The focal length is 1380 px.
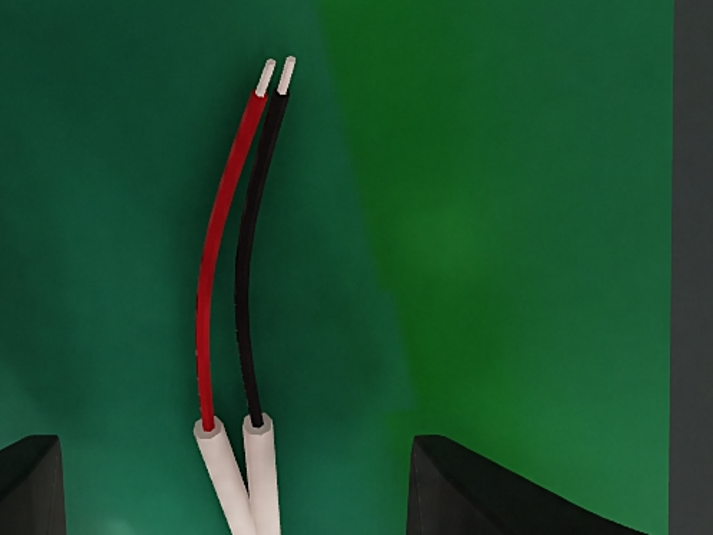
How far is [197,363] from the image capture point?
0.392 feet

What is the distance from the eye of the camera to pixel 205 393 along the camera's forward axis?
0.122 m

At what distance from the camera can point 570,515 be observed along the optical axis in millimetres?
87

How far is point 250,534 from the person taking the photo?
137 mm

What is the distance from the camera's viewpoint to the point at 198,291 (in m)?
0.113

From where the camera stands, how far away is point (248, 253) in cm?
11.0

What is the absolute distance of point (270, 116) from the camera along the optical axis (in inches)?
3.95

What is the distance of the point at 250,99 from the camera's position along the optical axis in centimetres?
10.0
